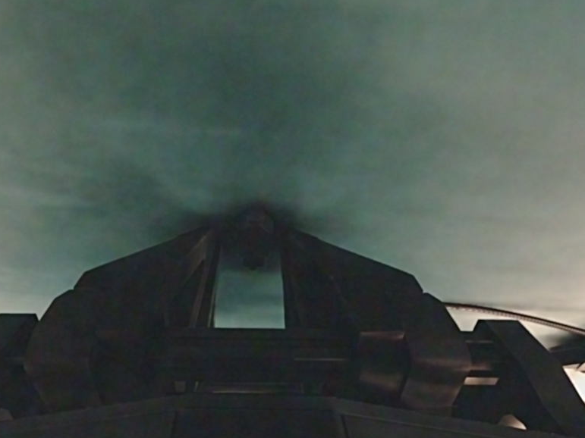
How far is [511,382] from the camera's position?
91 mm

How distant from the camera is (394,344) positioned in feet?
0.275

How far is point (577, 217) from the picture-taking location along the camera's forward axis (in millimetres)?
172

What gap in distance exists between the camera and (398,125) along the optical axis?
108 millimetres

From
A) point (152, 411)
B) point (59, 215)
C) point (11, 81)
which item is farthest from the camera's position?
point (59, 215)

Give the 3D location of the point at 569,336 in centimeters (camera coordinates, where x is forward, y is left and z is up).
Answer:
(41.3, -30.7, -12.9)

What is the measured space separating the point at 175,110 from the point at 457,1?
3.15 inches

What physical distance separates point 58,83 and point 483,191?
166 mm

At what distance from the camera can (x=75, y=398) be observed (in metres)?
0.074

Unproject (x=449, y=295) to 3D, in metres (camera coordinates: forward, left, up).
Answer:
(0.266, -0.117, -0.056)

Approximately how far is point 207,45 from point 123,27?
2.1cm

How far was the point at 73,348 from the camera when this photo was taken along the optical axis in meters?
0.069

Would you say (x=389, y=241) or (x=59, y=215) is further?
(x=389, y=241)

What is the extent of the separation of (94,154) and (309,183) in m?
0.085

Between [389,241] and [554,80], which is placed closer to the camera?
[554,80]

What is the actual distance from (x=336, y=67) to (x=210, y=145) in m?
0.049

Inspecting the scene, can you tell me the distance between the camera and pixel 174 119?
0.313ft

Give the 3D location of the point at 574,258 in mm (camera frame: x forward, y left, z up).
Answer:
(215, -165, -21)

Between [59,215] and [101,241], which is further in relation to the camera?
[101,241]

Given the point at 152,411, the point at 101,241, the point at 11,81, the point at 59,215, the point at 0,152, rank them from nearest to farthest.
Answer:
the point at 152,411
the point at 11,81
the point at 0,152
the point at 59,215
the point at 101,241

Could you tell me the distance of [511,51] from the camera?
89 millimetres

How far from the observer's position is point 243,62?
0.268 feet

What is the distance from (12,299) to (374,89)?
1.020 feet
